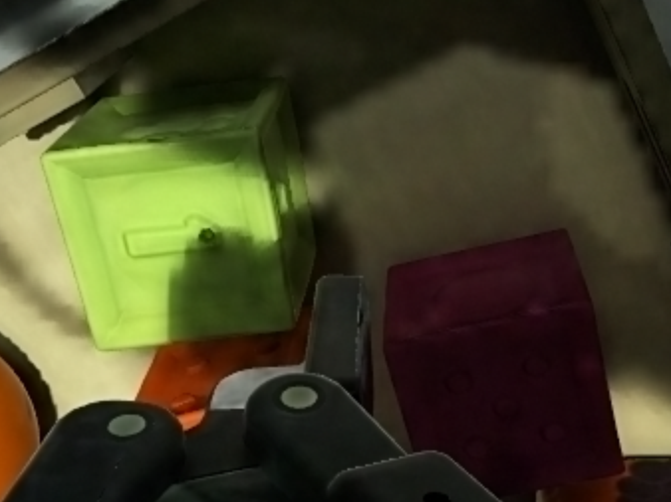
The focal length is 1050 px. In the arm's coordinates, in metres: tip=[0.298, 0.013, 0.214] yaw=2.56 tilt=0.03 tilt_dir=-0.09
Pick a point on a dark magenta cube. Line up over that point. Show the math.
Dark magenta cube: at (463, 318)
Where the gripper would land: (506, 100)
Offset right in the image ≈ -0.011 m
Offset up in the image ≈ -0.048 m
Image right, in the arm's axes = (cos(yaw), sin(yaw)) = (cos(2.56), sin(2.56)) = (-0.836, 0.549)
Image up, in the arm's axes = (-sin(yaw), cos(yaw)) = (-0.549, -0.836)
Move = offset right · image right + offset up · image up = -0.011 · (-0.836, 0.549) + (-0.048) · (-0.549, -0.836) = (0.036, 0.034) m
Goal = tip + move = (0.298, 0.013) + (0.036, 0.034) = (0.334, 0.047) m
Length of the move = √(0.036² + 0.034²) = 0.050 m
Lined up before the move (within 0.02 m)? 0.050 ≥ 0.02, so no
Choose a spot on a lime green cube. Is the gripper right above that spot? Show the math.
Lime green cube: at (151, 213)
Where the gripper would land: (506, 100)
Offset right in the image ≈ -0.090 m
Offset up in the image ≈ -0.017 m
Image right, in the arm's axes = (cos(yaw), sin(yaw)) = (cos(2.56), sin(2.56)) = (-0.836, 0.549)
Image up, in the arm's axes = (-sin(yaw), cos(yaw)) = (-0.549, -0.836)
Move = offset right · image right + offset up · image up = -0.090 · (-0.836, 0.549) + (-0.017) · (-0.549, -0.836) = (0.085, -0.035) m
Goal = tip + move = (0.298, 0.013) + (0.085, -0.035) = (0.383, -0.022) m
Length of the move = √(0.085² + (-0.035)²) = 0.092 m
Lined up (within 0.02 m)? 0.092 ≥ 0.02, so no
